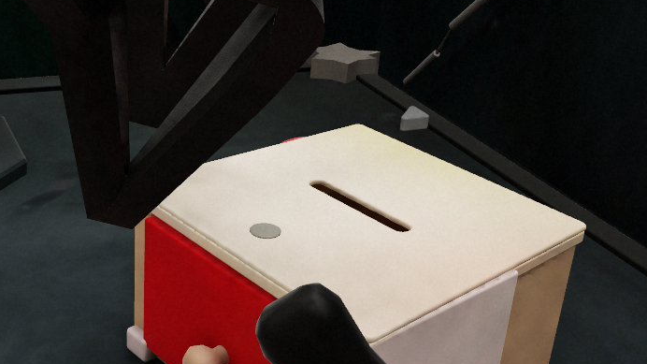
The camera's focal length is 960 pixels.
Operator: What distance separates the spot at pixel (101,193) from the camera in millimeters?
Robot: 202 mm
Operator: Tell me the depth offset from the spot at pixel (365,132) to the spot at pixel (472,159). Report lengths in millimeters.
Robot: 204 mm
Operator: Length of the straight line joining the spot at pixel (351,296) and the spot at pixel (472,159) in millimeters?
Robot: 375 mm
